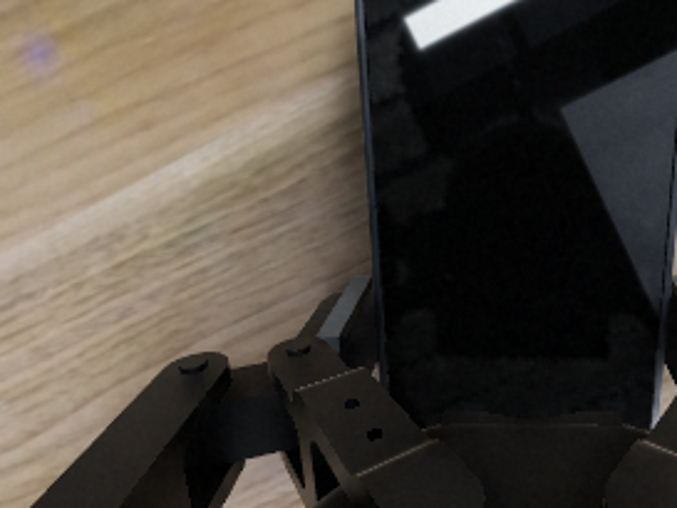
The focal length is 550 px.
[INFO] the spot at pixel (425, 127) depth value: 13.1 centimeters
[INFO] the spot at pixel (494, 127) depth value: 12.5 centimeters
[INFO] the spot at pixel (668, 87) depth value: 10.9 centimeters
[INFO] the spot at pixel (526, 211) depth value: 12.9 centimeters
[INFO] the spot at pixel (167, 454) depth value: 10.0 centimeters
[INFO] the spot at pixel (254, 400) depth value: 11.8 centimeters
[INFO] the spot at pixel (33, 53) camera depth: 19.6 centimeters
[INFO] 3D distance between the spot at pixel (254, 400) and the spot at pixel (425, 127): 7.0 centimeters
